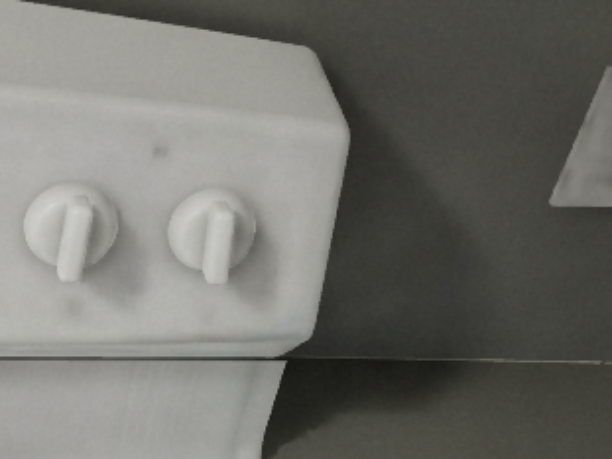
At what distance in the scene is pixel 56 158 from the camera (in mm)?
558

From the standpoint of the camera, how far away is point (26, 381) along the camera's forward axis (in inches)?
26.32

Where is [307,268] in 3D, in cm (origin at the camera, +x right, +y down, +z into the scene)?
(0.1, 2.1, 63.2)

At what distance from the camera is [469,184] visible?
774mm

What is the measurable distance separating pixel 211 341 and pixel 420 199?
20.3cm

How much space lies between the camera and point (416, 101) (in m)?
0.721

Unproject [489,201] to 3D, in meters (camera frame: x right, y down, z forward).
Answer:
(0.124, -0.019, 0.788)

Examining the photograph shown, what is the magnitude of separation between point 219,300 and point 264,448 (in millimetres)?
180

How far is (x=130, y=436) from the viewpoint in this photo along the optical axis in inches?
28.30

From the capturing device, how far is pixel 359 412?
0.816 metres

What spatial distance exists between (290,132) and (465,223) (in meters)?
0.239

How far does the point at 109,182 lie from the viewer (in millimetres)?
572

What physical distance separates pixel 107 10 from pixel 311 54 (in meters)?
0.118

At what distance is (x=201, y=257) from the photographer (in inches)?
23.37

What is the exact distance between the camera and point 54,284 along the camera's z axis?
0.591m

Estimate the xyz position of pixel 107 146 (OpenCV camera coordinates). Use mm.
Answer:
(-97, -40, 563)

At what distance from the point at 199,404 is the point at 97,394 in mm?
65
